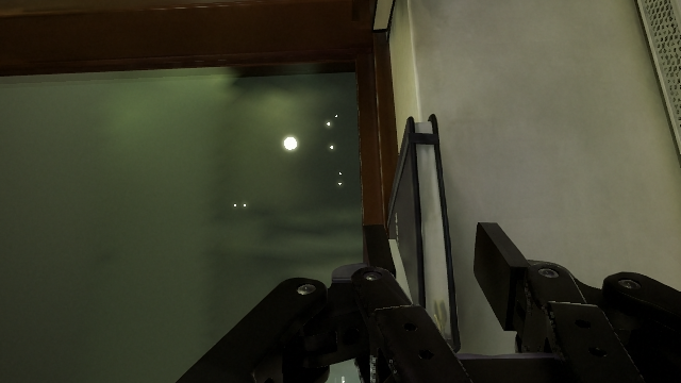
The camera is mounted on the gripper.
Q: Could you work out the distance between the point at (500, 259) and the large dark notebook at (426, 197)? Measure in mm.
A: 124 mm.
Q: I need the actual distance from the point at (414, 254) to the point at (519, 172), not the on-screen one. Measure in mm.
A: 123 mm.
Q: Looking at this photo, what's the depth of the large dark notebook at (426, 197)? Measure in mm.
A: 263 mm.
Q: Roughly how far is the point at (614, 217) from the point at (311, 367) in the actual scene? Measure in mm.
A: 286 mm.
